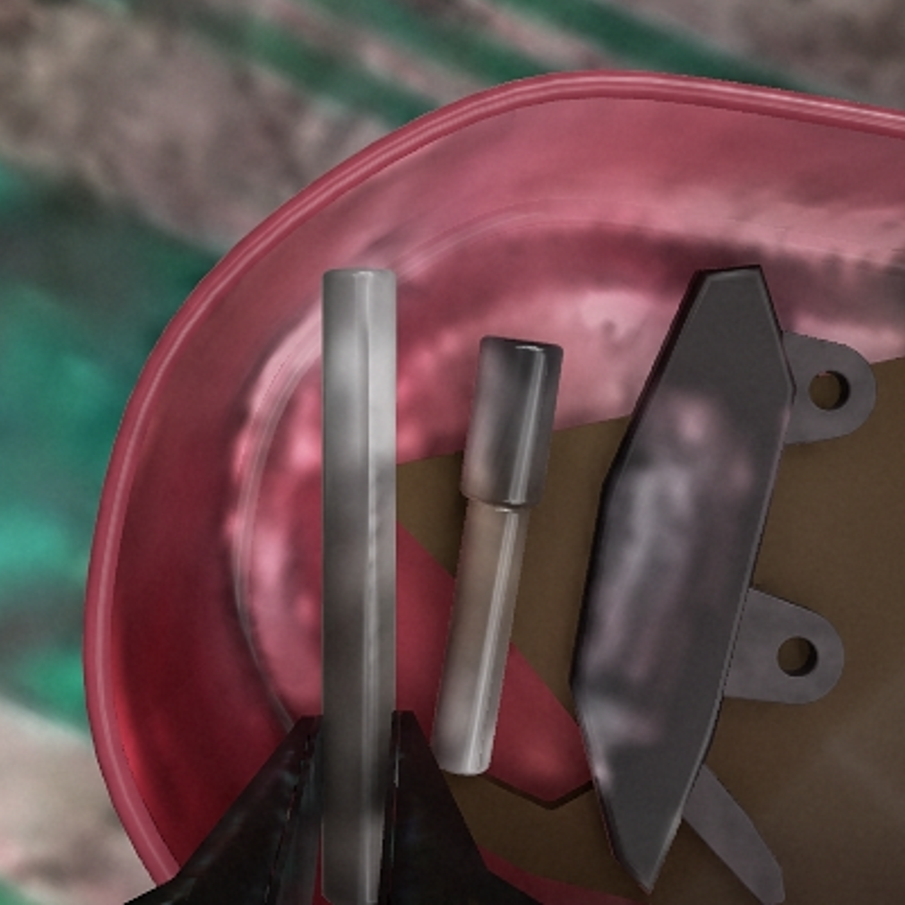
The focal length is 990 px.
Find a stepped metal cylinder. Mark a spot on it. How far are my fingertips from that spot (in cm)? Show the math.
Where the fingertips would meet: pixel (361, 723), depth ≈ 9.6 cm
Stepped metal cylinder: pixel (514, 363), depth ≈ 13.6 cm
Ahead = object depth − fingertip depth = 13.6 − 9.6 = 4.0 cm
Right of the fingertips ≈ 1.9 cm
Down from the fingertips ≈ -3.5 cm
Distance = √(ahead² + right² + down²) = √(4.0² + 1.9² + (-3.5)²) = 5.6 cm
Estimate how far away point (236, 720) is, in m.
0.143
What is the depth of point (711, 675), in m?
0.143
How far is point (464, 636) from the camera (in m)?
0.139
